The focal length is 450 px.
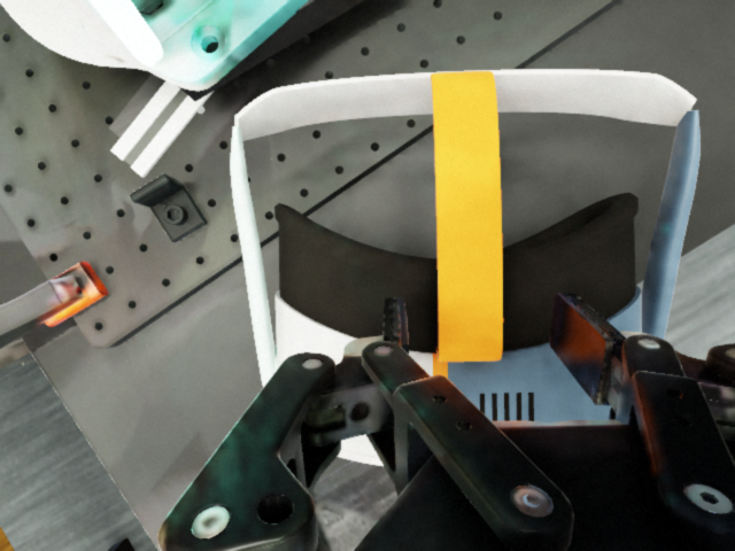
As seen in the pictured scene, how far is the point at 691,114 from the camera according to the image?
18.0 cm

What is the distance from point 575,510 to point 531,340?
0.120 m

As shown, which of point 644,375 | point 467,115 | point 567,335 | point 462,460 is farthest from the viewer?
point 467,115

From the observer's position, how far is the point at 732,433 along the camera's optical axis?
111 mm

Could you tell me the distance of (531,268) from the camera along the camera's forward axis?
0.184 metres

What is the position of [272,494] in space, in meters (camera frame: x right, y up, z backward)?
(-0.016, -0.036, -0.074)

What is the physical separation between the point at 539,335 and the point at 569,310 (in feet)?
0.135

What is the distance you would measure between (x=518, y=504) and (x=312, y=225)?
0.483 feet

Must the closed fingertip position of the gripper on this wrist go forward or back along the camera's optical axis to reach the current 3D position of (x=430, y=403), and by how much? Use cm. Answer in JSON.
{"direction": "back", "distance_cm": 7.8}

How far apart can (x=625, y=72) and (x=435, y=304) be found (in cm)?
12.0

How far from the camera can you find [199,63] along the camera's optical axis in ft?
0.710

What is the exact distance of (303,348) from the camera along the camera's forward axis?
0.640ft

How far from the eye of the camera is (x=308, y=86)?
0.600 feet

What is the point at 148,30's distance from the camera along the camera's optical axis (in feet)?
0.656

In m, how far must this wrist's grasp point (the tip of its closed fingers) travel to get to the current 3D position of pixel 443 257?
0.025

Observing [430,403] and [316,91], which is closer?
[430,403]

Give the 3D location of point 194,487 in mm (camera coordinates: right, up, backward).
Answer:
(-29, -36, -76)

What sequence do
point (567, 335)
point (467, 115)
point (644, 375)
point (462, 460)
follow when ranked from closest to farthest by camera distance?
point (462, 460), point (644, 375), point (567, 335), point (467, 115)

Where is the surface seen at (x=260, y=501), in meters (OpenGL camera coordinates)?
(-0.017, -0.037, -0.073)

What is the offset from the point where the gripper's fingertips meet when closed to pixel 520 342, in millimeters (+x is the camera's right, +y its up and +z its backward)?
(24, -13, -19)

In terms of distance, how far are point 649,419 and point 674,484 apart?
0.016 m

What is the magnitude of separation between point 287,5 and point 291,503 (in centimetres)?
22.2

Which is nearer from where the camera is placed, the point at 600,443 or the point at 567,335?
the point at 600,443

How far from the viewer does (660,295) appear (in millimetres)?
197

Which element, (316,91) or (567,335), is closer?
(567,335)

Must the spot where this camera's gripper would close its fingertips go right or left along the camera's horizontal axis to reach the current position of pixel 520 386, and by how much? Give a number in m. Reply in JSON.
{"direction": "right", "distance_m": 0.023}

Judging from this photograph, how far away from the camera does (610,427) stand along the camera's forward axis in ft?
0.296
